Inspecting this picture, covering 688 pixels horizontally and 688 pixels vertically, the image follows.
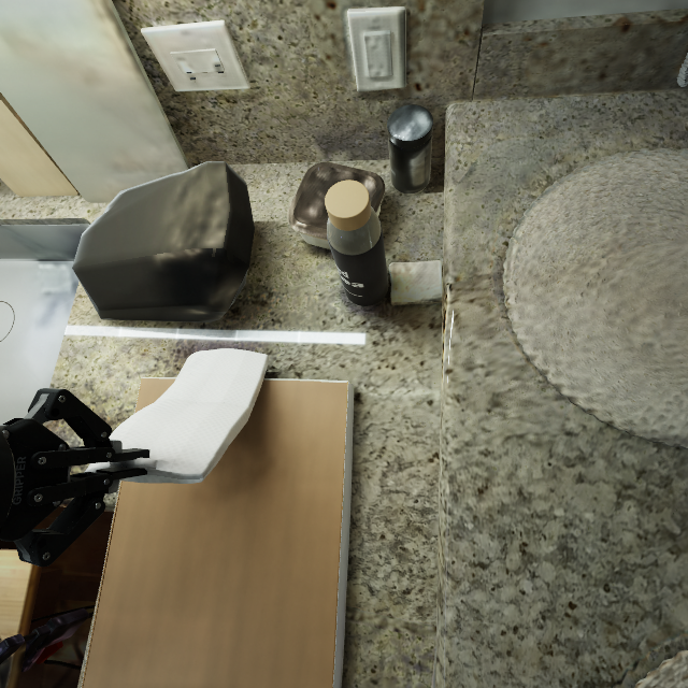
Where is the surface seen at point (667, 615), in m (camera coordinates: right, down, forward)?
(0.316, 0.265, 0.450)

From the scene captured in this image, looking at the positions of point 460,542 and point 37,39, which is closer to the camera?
point 460,542

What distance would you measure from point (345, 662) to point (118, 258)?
0.630 m

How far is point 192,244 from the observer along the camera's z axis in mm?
625

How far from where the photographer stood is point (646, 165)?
1.966 feet

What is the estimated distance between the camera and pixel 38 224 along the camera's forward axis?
2.949 feet

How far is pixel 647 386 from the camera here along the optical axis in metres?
0.514

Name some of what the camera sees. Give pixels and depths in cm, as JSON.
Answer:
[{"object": "black container", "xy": [180, 228], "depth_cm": 64.5}, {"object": "small whitish square", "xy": [404, 283], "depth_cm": 71.5}, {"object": "white towel", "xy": [230, 374], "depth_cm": 62.7}, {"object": "dark bottle", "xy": [353, 254], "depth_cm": 57.0}]

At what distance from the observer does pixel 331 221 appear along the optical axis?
1.764 ft

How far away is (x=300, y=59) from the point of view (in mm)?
632

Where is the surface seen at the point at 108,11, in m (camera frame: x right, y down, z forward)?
(-0.288, -0.406, 0.562)

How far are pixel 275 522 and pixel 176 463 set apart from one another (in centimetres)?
22.7

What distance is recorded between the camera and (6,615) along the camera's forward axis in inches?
29.22

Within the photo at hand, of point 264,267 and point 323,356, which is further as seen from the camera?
point 264,267

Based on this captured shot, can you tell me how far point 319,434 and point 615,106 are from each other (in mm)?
612

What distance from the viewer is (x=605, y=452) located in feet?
1.652

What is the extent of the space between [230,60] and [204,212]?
211 mm

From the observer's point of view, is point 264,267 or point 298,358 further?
point 264,267
